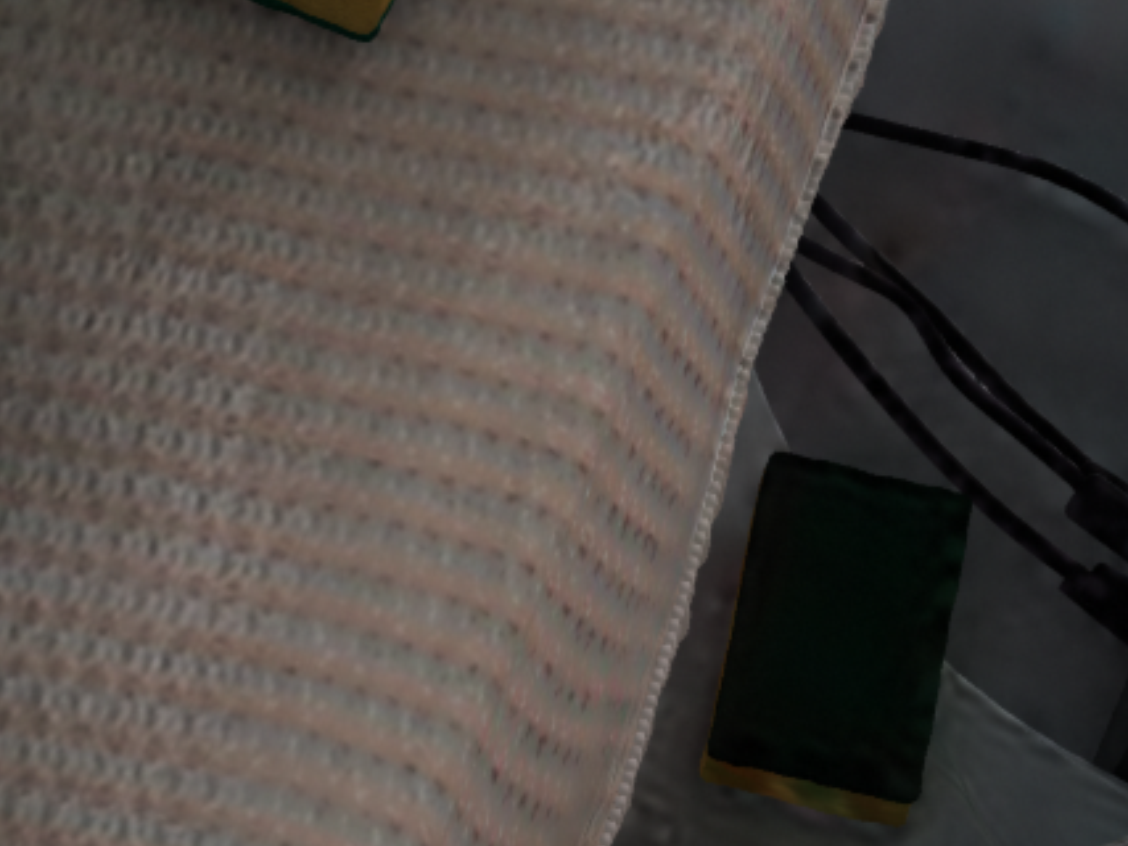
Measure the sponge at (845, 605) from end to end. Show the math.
Physical size: about 10.2 cm
Endpoints: (804, 806), (873, 473)
Size in pixels = sqrt((873 - 804)^2 + (806 - 473)^2) = 340 px
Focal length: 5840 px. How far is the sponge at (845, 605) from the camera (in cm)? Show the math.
Depth = focal length * physical size / size in pixels = 5840 * 10.2 / 340 = 175.2 cm
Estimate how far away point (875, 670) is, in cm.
173.3
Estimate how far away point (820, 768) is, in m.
1.723
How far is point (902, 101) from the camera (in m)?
2.005
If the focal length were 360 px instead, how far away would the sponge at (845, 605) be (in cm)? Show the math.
Depth = focal length * physical size / size in pixels = 360 * 10.2 / 340 = 10.8 cm
